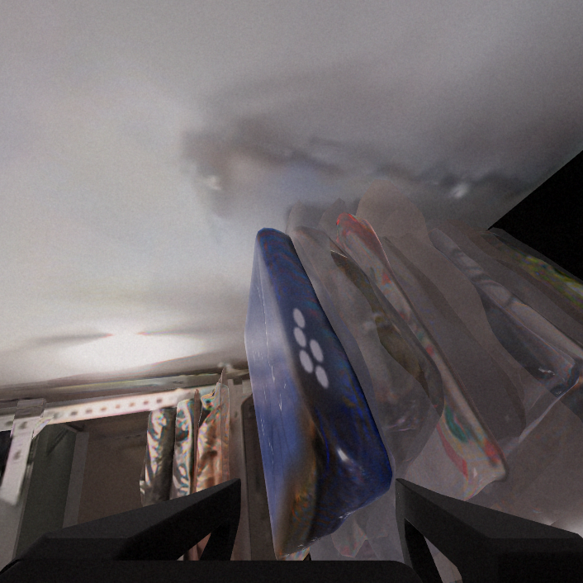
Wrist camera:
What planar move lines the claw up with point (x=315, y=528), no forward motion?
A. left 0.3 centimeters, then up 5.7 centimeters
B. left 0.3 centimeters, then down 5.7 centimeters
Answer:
B
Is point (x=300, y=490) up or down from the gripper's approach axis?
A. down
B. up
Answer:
A
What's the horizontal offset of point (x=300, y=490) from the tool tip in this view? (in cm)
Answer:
left 1.1 centimeters
